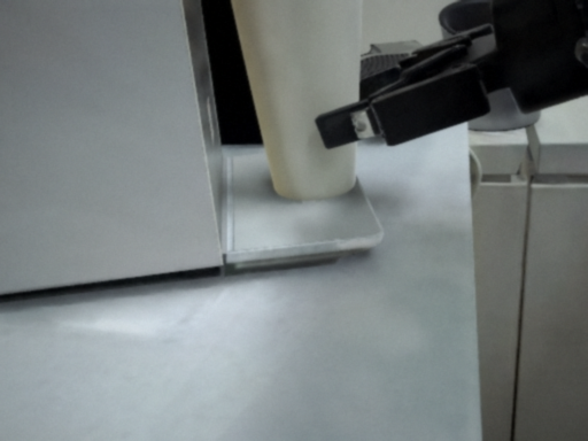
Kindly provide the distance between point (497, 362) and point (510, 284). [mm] 156
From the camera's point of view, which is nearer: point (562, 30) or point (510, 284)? point (562, 30)
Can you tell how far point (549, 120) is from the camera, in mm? 1034
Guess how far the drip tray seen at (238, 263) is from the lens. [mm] 407
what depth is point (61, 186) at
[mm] 367
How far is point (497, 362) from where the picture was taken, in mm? 1120
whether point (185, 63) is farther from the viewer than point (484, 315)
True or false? False.
